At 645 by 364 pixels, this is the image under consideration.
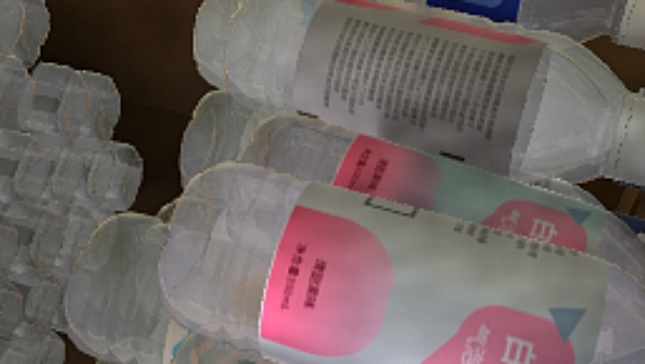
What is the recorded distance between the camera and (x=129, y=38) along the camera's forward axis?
2.134 ft

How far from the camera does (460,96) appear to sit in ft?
1.059

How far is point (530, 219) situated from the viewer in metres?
0.292

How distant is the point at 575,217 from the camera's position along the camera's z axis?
0.294 m

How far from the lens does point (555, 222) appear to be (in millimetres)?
292

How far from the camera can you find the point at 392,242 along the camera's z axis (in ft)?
0.816

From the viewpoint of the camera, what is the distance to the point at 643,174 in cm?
32.1

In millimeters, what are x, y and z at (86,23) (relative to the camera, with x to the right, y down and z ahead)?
(-179, -120, 648)

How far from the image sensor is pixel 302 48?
1.120ft
